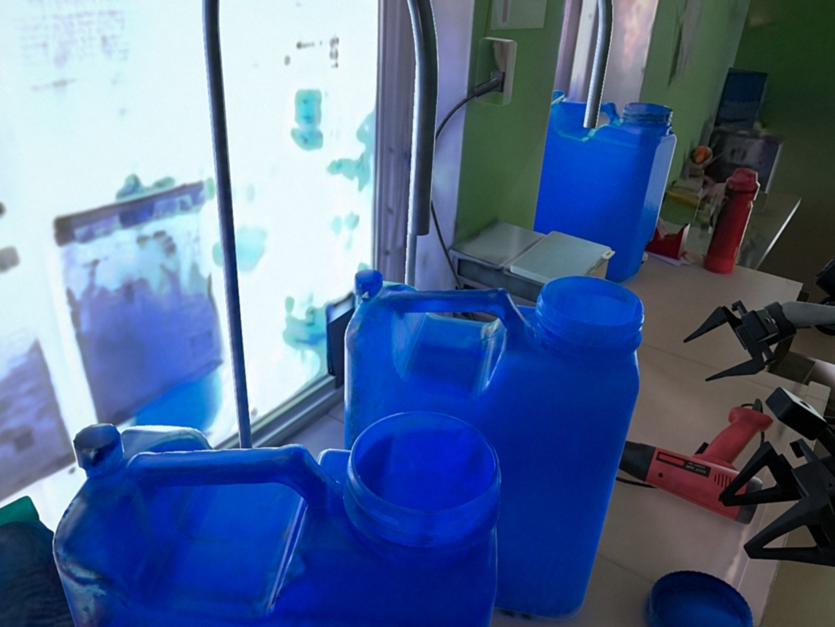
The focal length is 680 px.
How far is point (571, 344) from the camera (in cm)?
68.9
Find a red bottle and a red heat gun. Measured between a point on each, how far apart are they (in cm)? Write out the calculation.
Red bottle: pixel (738, 194), depth ≈ 169.3 cm
Red heat gun: pixel (644, 463), depth ≈ 104.6 cm
Gap in the image plane ≈ 69.0 cm
Depth gap = 169.3 − 104.6 = 64.7 cm
Total distance = √(gap in the image plane² + depth gap²) = √(69.0² + 64.7²) = 94.6 cm
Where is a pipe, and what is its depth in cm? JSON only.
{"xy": [235, 322], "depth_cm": 63.0}
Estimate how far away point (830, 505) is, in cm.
61.0
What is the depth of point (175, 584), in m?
0.499
